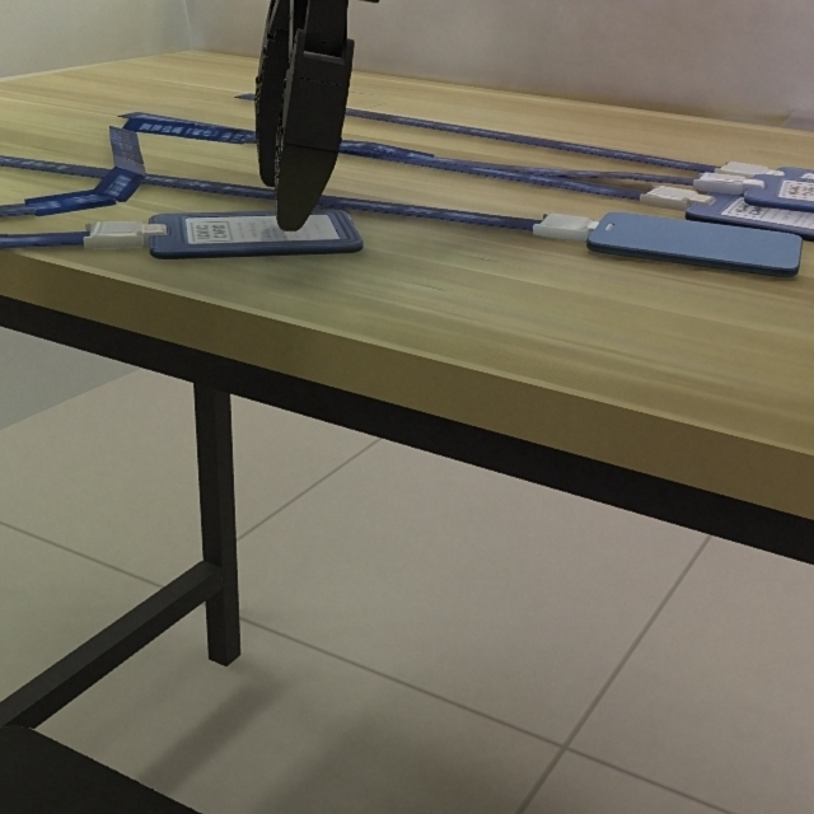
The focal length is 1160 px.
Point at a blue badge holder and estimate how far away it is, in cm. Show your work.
Position in the image: (336, 227)
Edge pixels: (149, 236), (357, 231)
Size in the image = √((357 - 149)² + (236 - 231)²) = 208 px
Physical size ≈ 10.9 cm
Distance = focal length × physical size / size in the image = 1160 × 10.9 / 208 = 60.8 cm
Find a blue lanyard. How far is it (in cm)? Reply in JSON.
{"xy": [387, 206], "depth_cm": 67.9}
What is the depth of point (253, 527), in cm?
177.2
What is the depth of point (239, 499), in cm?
184.7
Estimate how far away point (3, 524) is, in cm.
175.4
